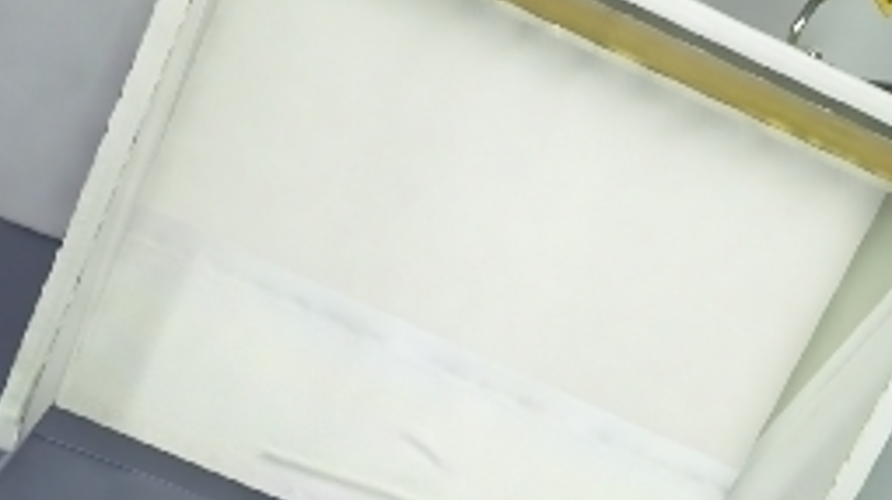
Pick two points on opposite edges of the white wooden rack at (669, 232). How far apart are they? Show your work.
Real size: about 32.5 cm
Edge pixels: (126, 79), (884, 447)
Apparent size = sqrt((884 - 126)^2 + (447 - 79)^2) = 843 px
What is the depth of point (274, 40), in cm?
50.3
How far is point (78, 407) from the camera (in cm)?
53.0
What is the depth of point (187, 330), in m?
0.53
